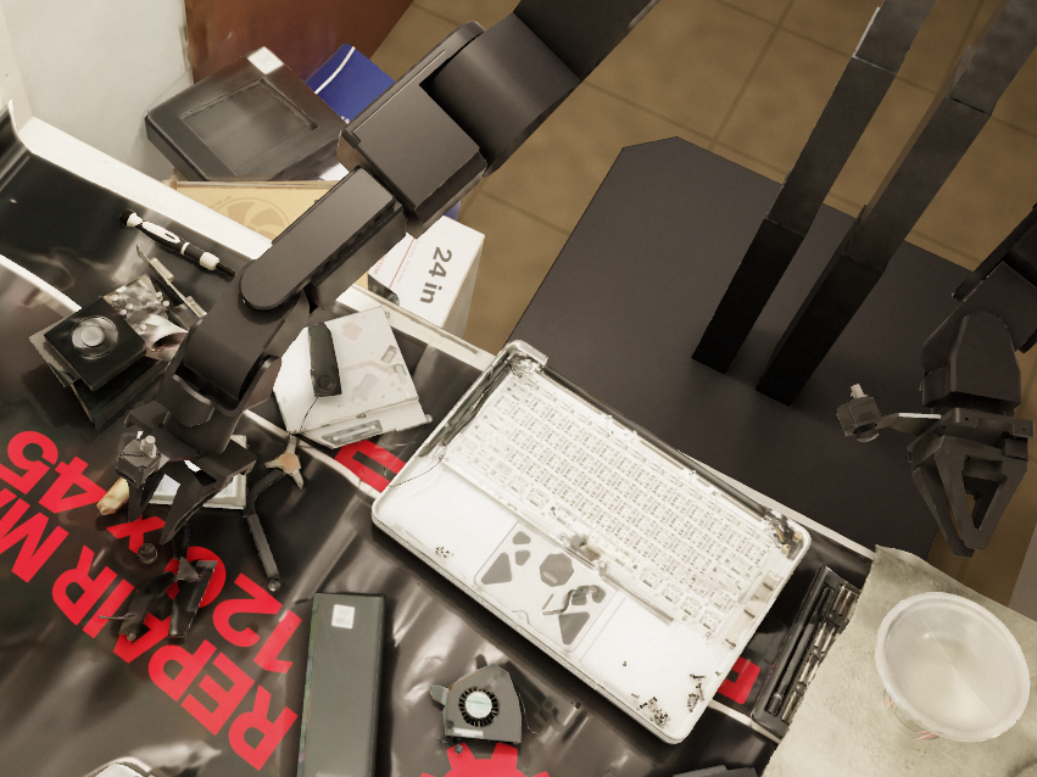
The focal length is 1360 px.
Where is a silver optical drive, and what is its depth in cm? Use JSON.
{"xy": [396, 397], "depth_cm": 127.2}
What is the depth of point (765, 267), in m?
1.636
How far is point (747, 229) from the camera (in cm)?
198.1
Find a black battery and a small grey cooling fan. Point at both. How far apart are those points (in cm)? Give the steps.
Black battery: pixel (336, 653), depth ≈ 114.1 cm
Small grey cooling fan: pixel (475, 711), depth ≈ 112.8 cm
Offset in the image plane ≈ 12.4 cm
Depth offset = 114.1 - 112.8 = 1.3 cm
Straight-line distance = sqrt(offset in the image plane^2 + depth offset^2) = sqrt(12.4^2 + 1.3^2) = 12.5 cm
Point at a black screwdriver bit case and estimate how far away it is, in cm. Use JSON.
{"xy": [799, 638], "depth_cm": 116.8}
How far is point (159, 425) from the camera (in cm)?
112.8
